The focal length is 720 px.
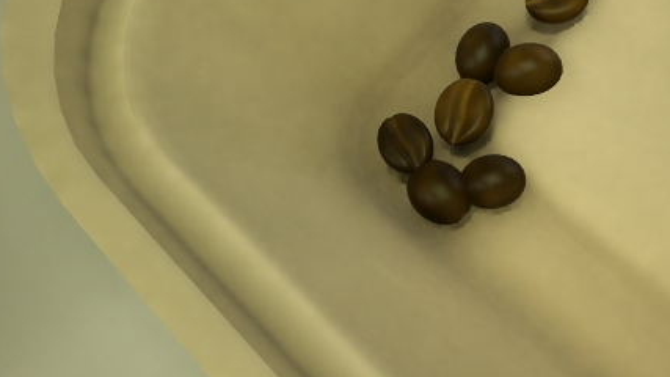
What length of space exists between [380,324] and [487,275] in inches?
1.32

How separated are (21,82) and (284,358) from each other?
40mm

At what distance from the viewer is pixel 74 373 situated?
0.120 meters

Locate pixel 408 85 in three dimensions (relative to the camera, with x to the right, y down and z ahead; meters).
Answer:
(0.012, -0.017, 0.117)

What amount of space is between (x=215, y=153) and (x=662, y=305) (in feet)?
0.204

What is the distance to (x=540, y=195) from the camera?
4.07 inches

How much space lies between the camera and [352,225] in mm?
94

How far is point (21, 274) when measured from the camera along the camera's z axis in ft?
0.423

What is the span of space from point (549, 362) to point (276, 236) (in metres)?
0.040

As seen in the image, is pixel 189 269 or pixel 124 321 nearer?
pixel 189 269

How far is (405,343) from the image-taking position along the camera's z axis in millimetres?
74

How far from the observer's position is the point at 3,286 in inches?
5.08

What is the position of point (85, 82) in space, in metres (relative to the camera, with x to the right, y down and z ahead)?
(-0.028, -0.012, 0.084)

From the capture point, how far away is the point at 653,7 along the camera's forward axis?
0.106m

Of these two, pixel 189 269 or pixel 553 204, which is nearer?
pixel 189 269

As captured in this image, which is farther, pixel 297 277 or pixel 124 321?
pixel 124 321

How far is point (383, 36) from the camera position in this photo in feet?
0.365
